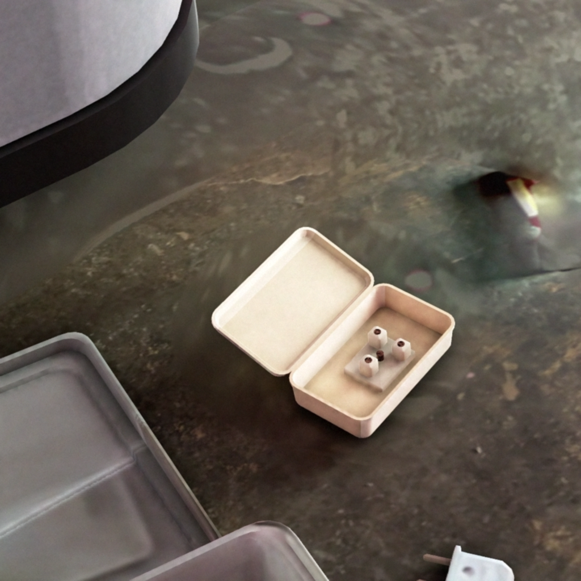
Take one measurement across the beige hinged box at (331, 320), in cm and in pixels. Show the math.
Physical size ≈ 12.7 cm
Edge pixels: (265, 261), (410, 391)
Apparent size = √((410 - 265)² + (391 - 261)²) = 195 px
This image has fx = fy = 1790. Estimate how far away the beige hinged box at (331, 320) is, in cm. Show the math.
Distance from the camera = focal length × physical size / apparent size = 1790 × 12.7 / 195 = 116.6 cm
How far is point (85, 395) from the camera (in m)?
1.12
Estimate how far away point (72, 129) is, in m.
1.16
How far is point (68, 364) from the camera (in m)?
1.14
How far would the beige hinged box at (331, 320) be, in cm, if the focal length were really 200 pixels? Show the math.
Distance from the camera = focal length × physical size / apparent size = 200 × 12.7 / 195 = 13.0 cm
